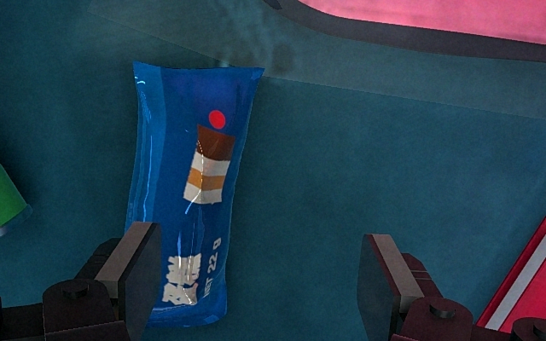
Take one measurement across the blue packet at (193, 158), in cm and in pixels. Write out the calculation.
Real size ≈ 10.9 cm
Opposite edges: (184, 326), (199, 68)
Size in pixels = √((199 - 184)² + (326 - 68)²) = 258 px
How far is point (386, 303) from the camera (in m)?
0.122
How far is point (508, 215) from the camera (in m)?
0.246
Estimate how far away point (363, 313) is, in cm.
14.6
